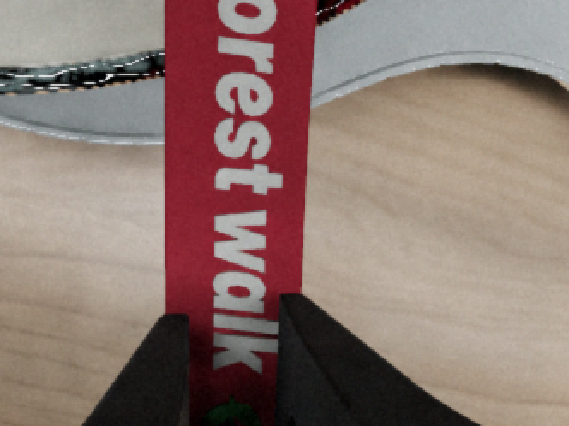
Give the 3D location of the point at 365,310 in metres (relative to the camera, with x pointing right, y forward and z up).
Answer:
(0.019, 0.188, -0.024)

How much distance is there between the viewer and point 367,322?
0.620 feet

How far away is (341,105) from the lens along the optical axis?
0.168 m

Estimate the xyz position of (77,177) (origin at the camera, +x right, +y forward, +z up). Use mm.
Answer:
(-46, 167, 8)

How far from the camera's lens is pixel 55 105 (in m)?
0.147

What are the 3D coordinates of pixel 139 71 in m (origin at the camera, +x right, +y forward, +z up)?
(-0.017, 0.091, 0.017)

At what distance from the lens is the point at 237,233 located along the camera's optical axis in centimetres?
8.6

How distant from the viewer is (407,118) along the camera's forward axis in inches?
6.72

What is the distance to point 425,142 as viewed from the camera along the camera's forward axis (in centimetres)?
17.3

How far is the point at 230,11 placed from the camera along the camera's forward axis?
0.080 metres

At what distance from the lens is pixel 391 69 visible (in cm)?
15.0

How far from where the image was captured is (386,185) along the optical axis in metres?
0.176
